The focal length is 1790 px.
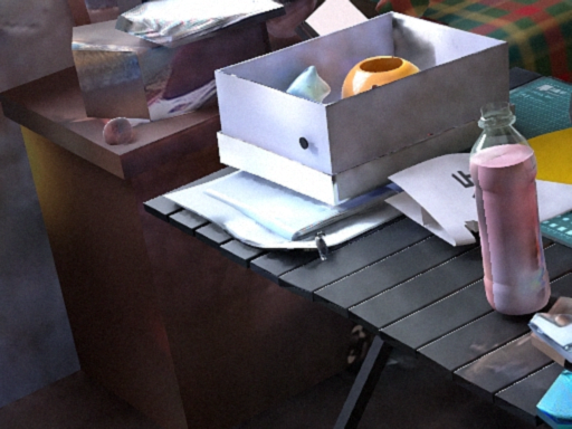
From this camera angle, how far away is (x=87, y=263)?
254.1 cm

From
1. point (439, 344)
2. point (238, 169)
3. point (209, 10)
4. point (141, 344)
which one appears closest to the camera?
point (439, 344)

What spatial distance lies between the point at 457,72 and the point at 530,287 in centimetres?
40.8

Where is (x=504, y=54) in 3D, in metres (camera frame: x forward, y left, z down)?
(2.069, -0.253, -0.186)

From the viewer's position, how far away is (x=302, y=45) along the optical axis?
7.009ft

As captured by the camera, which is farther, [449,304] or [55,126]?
[55,126]

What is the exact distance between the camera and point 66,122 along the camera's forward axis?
7.822 ft

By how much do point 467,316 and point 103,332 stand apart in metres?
0.966

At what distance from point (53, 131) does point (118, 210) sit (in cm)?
14.4

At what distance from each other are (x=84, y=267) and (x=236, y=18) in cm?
47.4

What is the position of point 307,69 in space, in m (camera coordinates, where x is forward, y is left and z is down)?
(2.115, -0.026, -0.171)

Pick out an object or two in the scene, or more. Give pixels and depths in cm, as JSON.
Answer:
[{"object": "box lid", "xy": [468, 133], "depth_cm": 206.1}, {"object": "white open box", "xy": [261, 116], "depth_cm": 202.5}, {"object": "pink bottle", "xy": [511, 159], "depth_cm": 164.8}]

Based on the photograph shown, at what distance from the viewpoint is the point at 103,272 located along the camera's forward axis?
2.505 metres

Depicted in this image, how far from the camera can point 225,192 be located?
2.061 m

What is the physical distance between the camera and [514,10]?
258.2 cm

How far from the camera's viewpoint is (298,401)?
2545 mm

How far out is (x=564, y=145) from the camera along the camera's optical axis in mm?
2000

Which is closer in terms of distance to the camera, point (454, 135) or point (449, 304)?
point (449, 304)
